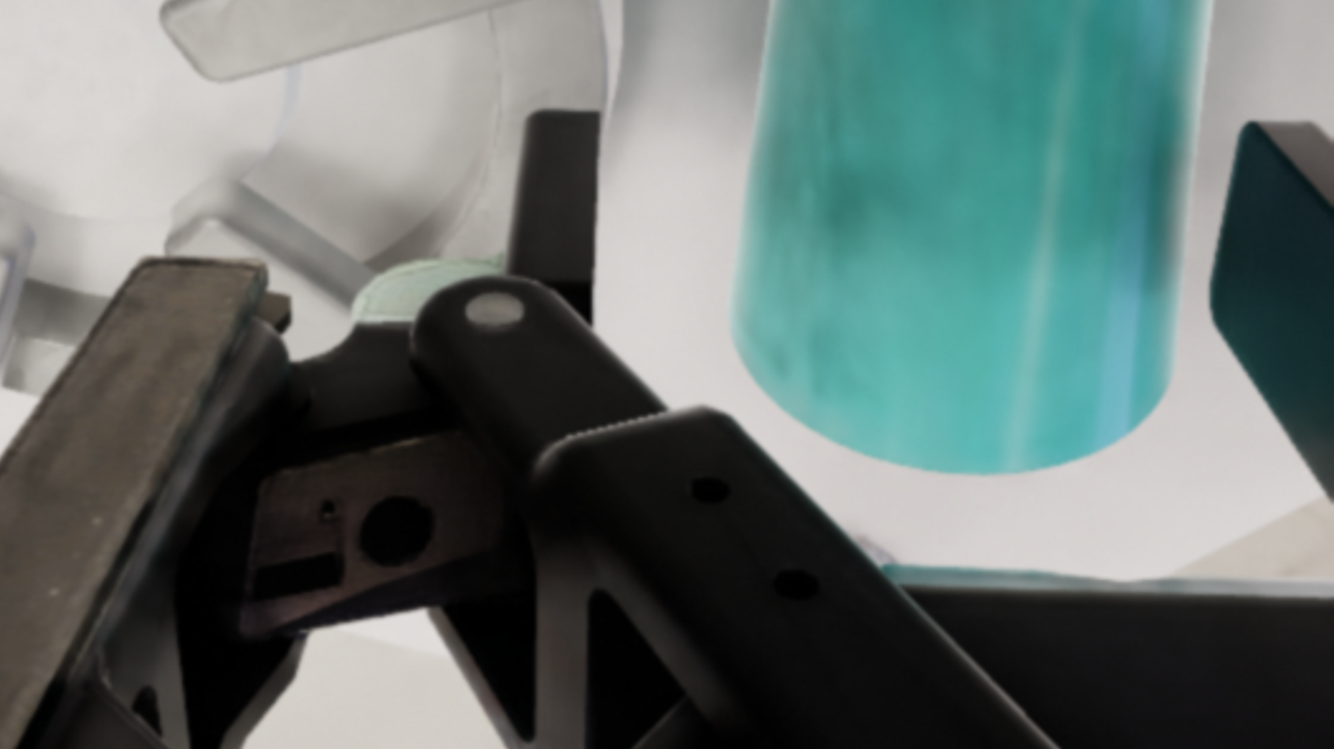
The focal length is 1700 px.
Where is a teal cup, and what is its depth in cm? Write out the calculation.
Location: (887, 206)
Edge pixels: (764, 50), (1202, 98)
Size in pixels = √((1202 - 764)² + (98 - 50)²) = 441 px
Actual size ≈ 4.1 cm
Depth = focal length · actual size / size in pixels = 1700 · 4.1 / 441 = 15.8 cm
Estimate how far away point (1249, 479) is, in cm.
23.9
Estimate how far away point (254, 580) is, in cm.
11.9
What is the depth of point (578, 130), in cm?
15.7
